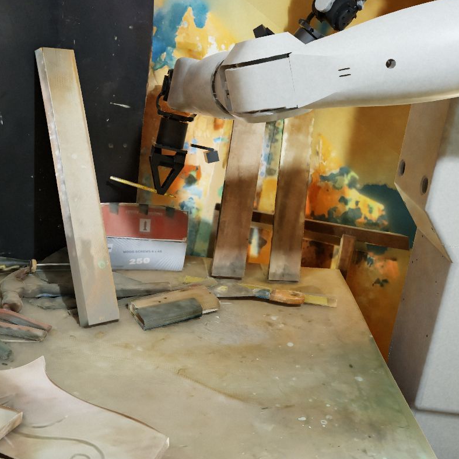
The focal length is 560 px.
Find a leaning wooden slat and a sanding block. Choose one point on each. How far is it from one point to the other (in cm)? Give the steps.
Leaning wooden slat: at (286, 186), depth ≈ 118.4 cm
Sanding block: at (152, 308), depth ≈ 98.6 cm
Difference in the image plane ≈ 34.2 cm
Depth difference = 118.4 − 98.6 = 19.8 cm
Distance = √(difference in the image plane² + depth difference²) = √(34.2² + 19.8²) = 39.5 cm
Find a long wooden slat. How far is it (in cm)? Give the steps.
Position in the image: (94, 290)
Opposite edges: (54, 48), (100, 323)
Size in pixels = √((100 − 54)² + (323 − 48)²) = 279 px
Actual size ≈ 49.1 cm
Depth = focal length × actual size ÷ size in pixels = 560 × 49.1 ÷ 279 = 98.6 cm
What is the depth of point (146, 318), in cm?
95.7
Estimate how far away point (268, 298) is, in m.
1.09
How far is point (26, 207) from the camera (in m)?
1.07
